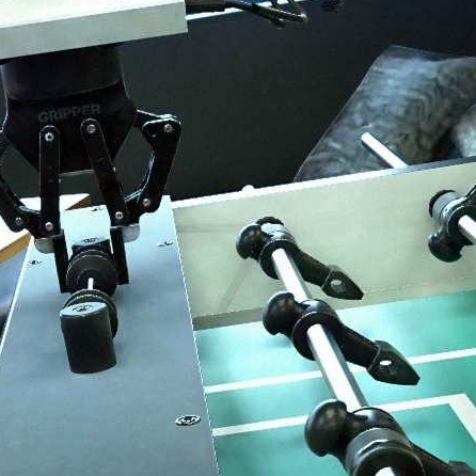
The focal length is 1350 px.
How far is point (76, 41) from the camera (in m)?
0.730
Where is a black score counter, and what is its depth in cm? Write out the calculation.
Location: (97, 346)
Endpoints: (81, 303), (95, 372)
Size in pixels = √((95 - 81)² + (372 - 303)²) = 70 px
Real size ≈ 3.9 cm
Depth = focal length · real size / size in pixels = 1350 · 3.9 / 70 = 75.2 cm
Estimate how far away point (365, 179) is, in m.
1.127
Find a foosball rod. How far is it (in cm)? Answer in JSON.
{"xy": [307, 322], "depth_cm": 84.6}
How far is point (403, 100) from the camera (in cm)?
254.6
